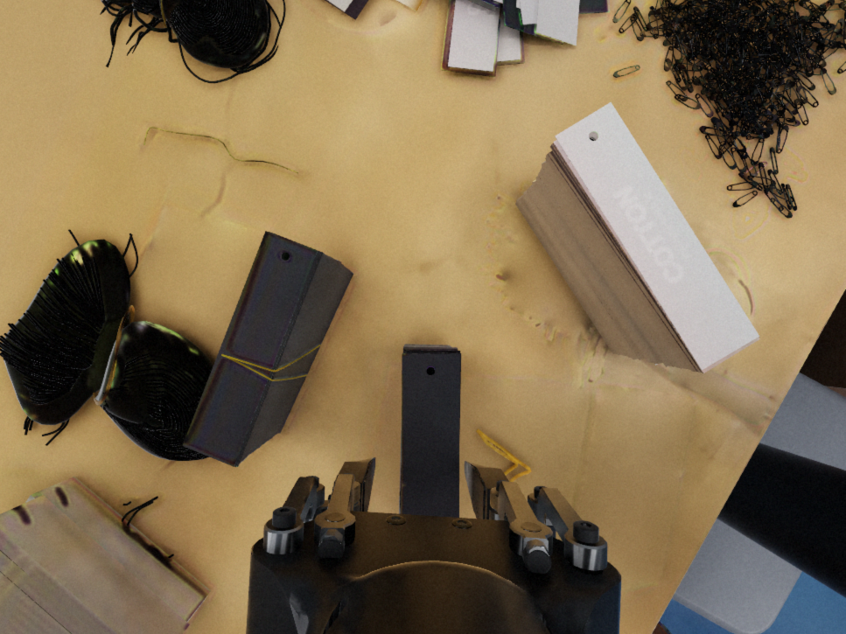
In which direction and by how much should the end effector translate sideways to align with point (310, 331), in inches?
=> Left by 2.7 in
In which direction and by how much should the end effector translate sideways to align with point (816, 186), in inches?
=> Right by 11.1 in
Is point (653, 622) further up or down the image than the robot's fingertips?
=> Down
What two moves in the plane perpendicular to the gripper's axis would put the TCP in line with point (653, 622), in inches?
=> Right by 6.5 in, down by 5.2 in
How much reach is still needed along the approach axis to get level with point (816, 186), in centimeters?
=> 7.9 cm
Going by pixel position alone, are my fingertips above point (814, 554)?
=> Yes
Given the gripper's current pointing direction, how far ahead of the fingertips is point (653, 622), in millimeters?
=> 82 mm
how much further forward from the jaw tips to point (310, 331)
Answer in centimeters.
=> 4.4 cm
